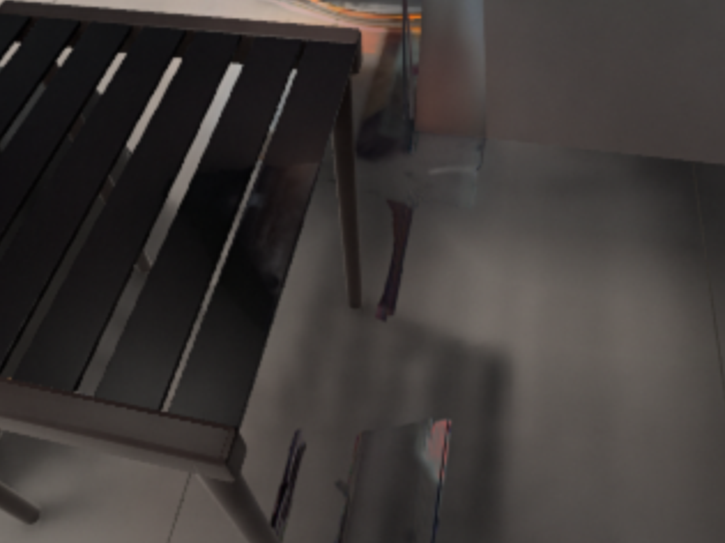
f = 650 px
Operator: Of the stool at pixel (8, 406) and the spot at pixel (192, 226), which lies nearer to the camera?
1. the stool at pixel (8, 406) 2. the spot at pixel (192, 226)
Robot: 1
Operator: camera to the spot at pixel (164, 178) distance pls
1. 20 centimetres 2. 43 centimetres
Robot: 2
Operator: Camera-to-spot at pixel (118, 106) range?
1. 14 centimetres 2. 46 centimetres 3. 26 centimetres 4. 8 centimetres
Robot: 2
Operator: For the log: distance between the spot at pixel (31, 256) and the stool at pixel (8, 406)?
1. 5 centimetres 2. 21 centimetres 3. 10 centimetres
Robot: 3
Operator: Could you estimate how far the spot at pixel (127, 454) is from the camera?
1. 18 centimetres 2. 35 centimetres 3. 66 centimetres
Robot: 2
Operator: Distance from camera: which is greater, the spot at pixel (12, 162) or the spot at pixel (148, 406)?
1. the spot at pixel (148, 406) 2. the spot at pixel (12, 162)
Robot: 2
